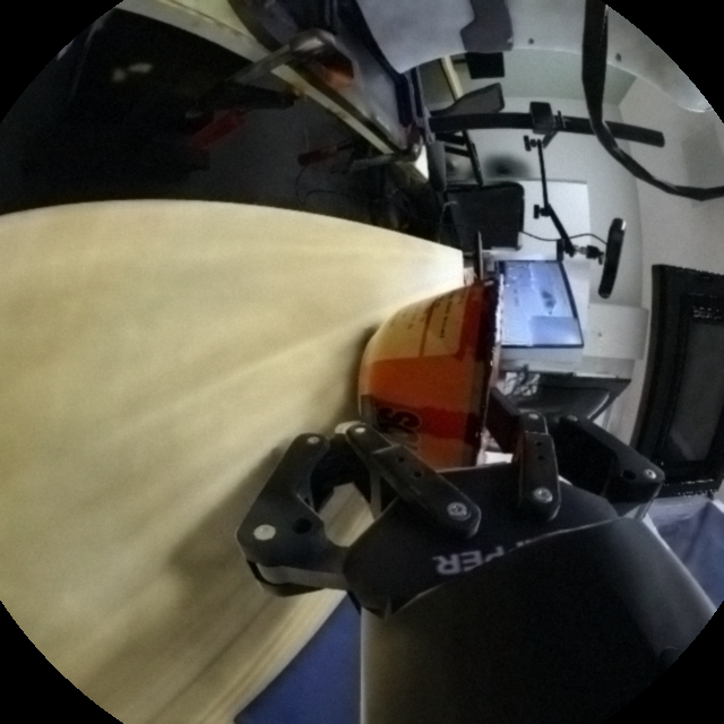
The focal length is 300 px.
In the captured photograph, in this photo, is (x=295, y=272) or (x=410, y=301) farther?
(x=410, y=301)

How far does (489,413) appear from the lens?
151 millimetres

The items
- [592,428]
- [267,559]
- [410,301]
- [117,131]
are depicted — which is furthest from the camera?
[117,131]

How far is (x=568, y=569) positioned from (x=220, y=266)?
11.3 cm

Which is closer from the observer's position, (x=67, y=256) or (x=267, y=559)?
(x=67, y=256)

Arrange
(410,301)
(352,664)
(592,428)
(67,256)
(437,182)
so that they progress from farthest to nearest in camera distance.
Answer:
(437,182), (410,301), (352,664), (592,428), (67,256)

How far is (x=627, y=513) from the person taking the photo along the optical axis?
61 mm

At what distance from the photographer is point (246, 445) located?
0.102 meters

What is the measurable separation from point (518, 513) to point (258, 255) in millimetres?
120

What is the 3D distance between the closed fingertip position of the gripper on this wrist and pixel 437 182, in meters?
1.806

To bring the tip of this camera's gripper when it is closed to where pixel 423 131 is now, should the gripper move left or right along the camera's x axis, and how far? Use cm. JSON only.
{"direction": "right", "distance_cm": 6.1}

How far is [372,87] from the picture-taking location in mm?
248

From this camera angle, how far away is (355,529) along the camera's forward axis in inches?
7.70

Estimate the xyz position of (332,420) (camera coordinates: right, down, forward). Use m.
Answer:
(-0.016, 0.031, 0.158)

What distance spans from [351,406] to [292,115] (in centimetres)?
161.8

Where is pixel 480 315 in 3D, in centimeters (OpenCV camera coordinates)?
(5.3, -2.1, 12.7)

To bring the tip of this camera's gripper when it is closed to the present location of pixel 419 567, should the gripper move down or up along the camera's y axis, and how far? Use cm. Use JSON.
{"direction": "down", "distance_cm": 2.3}

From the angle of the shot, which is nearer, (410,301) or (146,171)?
(410,301)

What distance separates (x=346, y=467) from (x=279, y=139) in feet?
4.912

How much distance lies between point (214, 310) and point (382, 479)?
7.7 cm

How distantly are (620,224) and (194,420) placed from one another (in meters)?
0.659

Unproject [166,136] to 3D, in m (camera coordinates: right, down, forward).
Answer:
(-0.546, -0.632, 0.537)

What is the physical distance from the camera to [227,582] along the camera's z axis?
88 mm

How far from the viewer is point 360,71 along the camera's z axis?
218mm

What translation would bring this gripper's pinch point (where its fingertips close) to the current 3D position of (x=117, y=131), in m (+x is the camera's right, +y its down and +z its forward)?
(-0.609, -0.561, 0.206)

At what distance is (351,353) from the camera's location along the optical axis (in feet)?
0.566

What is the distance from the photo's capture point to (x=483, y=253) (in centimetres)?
175.8
